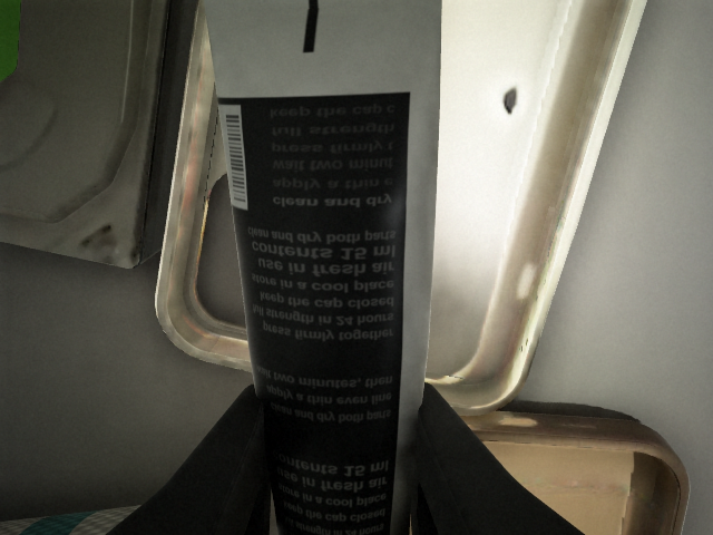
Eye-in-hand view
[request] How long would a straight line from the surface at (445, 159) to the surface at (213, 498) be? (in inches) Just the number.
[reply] 4.0
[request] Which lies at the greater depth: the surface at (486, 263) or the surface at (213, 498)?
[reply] surface at (486, 263)
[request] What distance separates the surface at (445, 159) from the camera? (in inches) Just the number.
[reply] 6.4
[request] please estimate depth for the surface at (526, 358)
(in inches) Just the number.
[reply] 6.3
